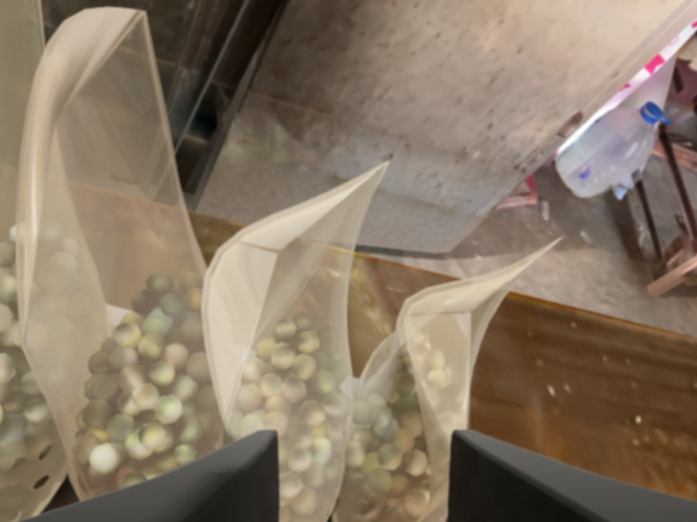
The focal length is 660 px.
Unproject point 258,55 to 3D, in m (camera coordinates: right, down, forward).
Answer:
(-0.116, -0.265, 0.847)

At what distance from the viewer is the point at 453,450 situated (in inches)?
3.55

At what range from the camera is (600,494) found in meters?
0.05

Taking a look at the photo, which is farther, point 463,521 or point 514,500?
point 463,521

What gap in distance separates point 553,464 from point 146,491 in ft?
0.12

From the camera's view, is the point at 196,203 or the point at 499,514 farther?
the point at 196,203

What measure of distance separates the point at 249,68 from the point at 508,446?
879 millimetres

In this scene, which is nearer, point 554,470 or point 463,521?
point 554,470

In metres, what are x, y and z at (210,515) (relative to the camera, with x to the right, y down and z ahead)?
(-0.010, 0.019, 0.050)

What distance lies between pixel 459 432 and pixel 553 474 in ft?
0.09

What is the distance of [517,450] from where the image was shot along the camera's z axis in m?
0.07

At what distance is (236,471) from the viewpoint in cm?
6.0

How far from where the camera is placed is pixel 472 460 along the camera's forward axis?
77 mm

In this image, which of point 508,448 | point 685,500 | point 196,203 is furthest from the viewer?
point 196,203

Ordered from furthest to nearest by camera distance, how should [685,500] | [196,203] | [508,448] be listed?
[196,203]
[508,448]
[685,500]

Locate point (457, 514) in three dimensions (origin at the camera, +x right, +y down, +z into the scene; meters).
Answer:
(0.014, 0.033, 0.087)

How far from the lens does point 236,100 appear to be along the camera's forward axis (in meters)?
0.95

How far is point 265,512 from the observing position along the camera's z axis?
0.07 metres

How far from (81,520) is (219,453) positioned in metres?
0.03

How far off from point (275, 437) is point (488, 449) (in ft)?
0.09

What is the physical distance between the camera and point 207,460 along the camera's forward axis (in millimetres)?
66

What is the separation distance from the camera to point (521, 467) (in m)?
0.06

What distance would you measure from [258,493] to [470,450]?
25 mm
